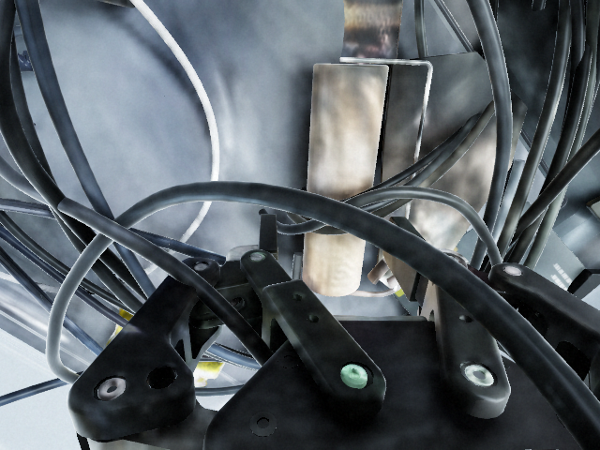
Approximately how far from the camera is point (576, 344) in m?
0.101

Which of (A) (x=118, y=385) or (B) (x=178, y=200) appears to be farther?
(B) (x=178, y=200)

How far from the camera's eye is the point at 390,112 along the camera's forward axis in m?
0.186

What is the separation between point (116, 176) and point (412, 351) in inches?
6.88

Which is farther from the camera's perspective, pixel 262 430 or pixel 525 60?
pixel 525 60

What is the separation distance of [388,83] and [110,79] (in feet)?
0.459

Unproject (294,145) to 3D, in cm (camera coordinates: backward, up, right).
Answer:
(-19.5, 4.3, -0.3)

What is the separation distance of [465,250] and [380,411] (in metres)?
0.181

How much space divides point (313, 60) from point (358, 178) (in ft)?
0.208

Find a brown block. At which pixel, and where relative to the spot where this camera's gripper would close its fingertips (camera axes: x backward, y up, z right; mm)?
(346, 93), offset (17, 58, 6)

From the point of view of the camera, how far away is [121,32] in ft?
0.538

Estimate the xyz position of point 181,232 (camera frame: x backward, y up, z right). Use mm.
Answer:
(-210, -5, -71)

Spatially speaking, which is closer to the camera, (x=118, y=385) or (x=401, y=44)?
(x=118, y=385)

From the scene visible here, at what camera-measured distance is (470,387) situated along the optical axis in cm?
7.1

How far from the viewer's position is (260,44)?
172 mm

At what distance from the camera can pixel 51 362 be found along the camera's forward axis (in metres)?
0.168

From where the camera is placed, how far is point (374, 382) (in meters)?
0.070

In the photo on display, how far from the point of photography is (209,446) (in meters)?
0.065
